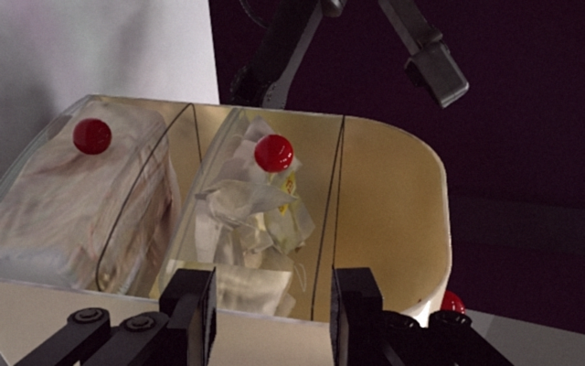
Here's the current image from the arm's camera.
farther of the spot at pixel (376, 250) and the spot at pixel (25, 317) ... spot at pixel (376, 250)
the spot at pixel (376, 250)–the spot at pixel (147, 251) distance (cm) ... 14.0
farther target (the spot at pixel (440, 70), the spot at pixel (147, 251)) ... spot at pixel (440, 70)
